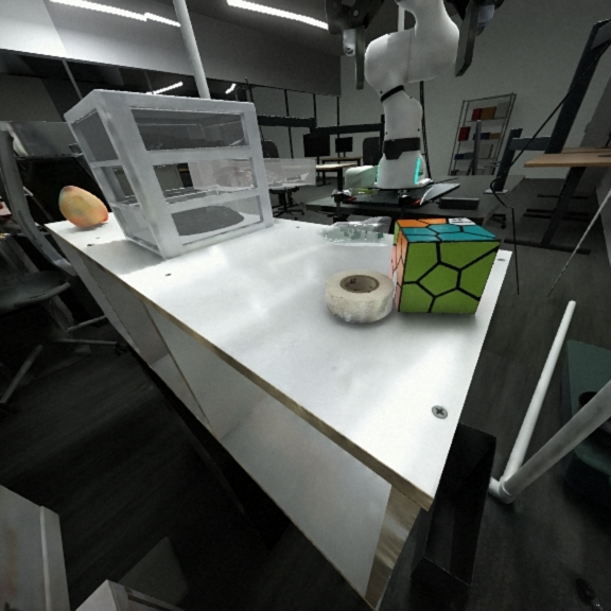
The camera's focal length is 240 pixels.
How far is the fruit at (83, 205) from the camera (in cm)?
50.7
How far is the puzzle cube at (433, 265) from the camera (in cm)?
17.6
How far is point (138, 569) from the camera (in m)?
0.634
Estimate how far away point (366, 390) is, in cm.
13.1
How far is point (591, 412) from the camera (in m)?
0.459
